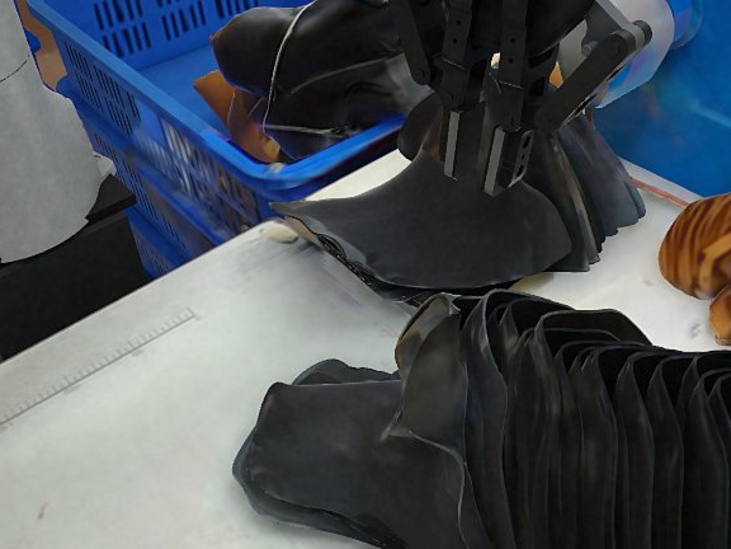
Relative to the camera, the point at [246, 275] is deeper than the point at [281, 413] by 145 millimetres.
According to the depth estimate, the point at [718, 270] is 612 millimetres from the camera.
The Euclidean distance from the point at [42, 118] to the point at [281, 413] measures 329 millimetres.
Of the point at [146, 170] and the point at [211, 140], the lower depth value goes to the point at [211, 140].
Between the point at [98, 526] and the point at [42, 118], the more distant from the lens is the point at [42, 118].
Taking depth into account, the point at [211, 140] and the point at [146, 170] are 243 millimetres apart.
